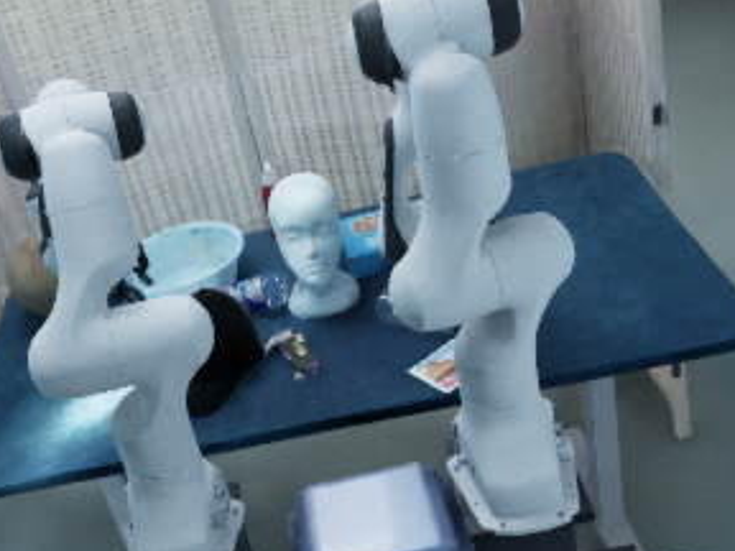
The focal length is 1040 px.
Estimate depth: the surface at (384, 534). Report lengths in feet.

4.8

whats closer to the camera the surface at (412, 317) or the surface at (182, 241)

surface at (412, 317)

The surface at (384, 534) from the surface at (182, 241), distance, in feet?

3.2

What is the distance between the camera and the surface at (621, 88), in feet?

8.0

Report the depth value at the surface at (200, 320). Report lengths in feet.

4.5

